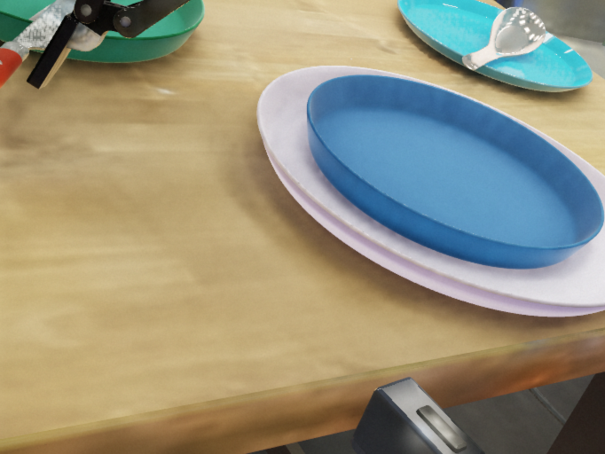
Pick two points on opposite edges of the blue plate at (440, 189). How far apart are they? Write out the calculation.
Real span ≈ 18.3 cm
Edge pixels: (306, 102), (588, 242)
Span in the image = sqrt((588 - 306)^2 + (242 - 102)^2) = 315 px
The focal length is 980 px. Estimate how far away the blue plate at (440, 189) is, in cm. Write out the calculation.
Distance = focal length * real span / span in the image = 980 * 18.3 / 315 = 56.9 cm
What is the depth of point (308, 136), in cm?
55.5
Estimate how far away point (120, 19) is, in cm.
45.9
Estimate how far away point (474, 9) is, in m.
0.908
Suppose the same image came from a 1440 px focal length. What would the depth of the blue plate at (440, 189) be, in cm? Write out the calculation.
Distance = focal length * real span / span in the image = 1440 * 18.3 / 315 = 83.7 cm
